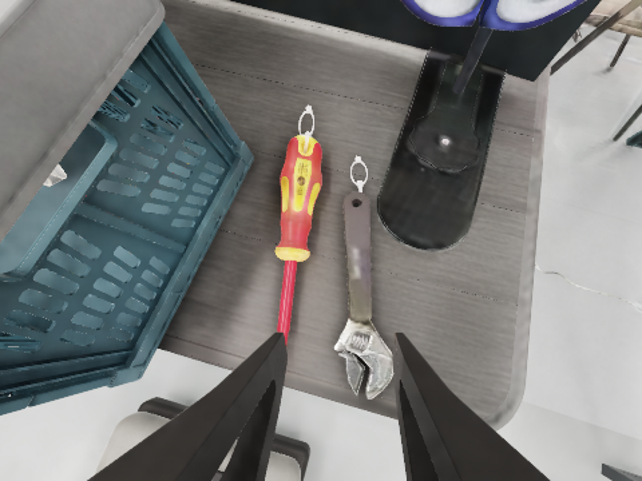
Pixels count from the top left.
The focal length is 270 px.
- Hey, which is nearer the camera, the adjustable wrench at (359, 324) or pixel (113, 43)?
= pixel (113, 43)
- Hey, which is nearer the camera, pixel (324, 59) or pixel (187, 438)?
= pixel (187, 438)
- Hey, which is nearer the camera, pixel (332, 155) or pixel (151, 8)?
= pixel (151, 8)
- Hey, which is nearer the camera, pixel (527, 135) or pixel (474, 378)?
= pixel (474, 378)
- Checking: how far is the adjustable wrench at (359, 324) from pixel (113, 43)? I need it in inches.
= 7.7
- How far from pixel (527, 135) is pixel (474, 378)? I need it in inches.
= 8.6
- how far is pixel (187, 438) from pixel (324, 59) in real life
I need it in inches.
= 12.2
